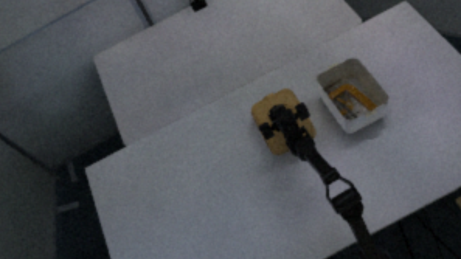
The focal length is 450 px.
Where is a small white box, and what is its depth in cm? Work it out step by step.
Position in the image: (337, 72)
Endpoints: (332, 65), (373, 122)
Span in the image = √((373 − 332)² + (122 − 65)²) = 70 px
Real span ≈ 27.0 cm
Distance = focal length × real span / span in the image = 450 × 27.0 / 70 = 173.6 cm
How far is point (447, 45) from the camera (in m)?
1.845
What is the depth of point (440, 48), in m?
1.847
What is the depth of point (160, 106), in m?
2.060
